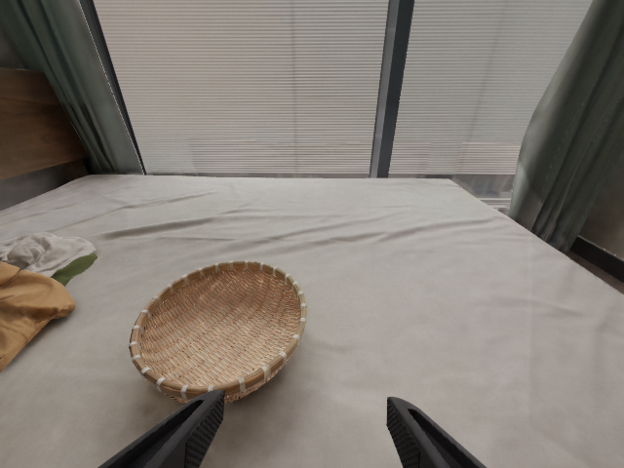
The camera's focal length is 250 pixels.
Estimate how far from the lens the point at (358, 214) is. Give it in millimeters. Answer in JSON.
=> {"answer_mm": 981}
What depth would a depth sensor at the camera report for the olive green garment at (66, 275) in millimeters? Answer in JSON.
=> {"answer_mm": 632}
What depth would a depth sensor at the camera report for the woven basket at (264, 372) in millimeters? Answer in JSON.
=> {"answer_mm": 337}
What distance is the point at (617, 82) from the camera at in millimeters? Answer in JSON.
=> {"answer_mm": 1101}
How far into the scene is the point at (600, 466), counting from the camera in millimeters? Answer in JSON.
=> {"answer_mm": 318}
